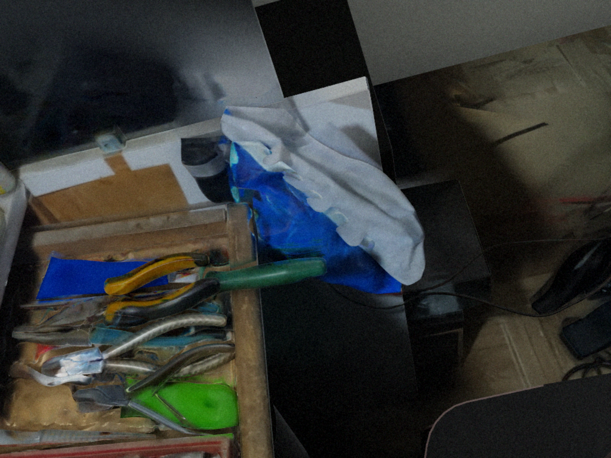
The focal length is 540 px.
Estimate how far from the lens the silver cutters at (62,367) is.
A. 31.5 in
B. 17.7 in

B. 17.7 in

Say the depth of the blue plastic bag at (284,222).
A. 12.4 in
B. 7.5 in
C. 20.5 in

C. 20.5 in

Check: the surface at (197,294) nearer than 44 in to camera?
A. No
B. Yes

B. Yes

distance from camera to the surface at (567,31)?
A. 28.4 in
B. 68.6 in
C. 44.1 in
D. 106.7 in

B. 68.6 in

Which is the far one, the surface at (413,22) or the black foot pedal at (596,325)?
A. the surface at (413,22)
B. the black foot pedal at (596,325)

A. the surface at (413,22)

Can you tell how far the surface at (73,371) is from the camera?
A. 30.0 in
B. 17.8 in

B. 17.8 in

